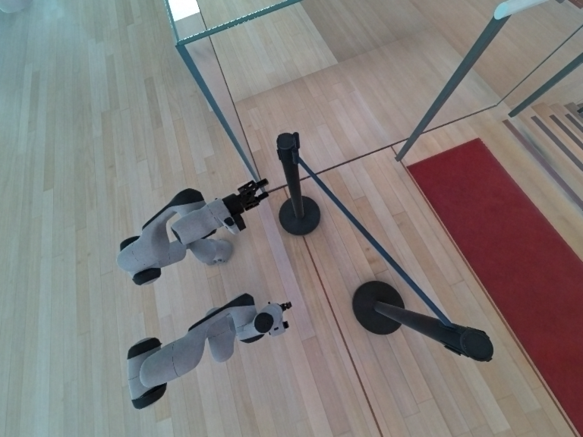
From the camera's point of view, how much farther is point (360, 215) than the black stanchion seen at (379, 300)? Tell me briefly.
Roughly 0.22 meters farther from the camera.

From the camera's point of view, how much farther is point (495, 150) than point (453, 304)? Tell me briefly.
Roughly 0.26 meters farther from the camera.

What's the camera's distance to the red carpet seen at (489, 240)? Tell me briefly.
Somewhere near 1.32 meters.

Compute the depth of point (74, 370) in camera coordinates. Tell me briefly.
1.35 meters, roughly.

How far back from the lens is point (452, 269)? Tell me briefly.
About 1.29 meters from the camera.

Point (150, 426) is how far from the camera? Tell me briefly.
Estimated at 1.21 meters.

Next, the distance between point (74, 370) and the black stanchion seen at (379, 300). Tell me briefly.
About 2.13 meters, straight-line.

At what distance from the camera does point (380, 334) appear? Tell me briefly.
Somewhere near 1.23 meters.

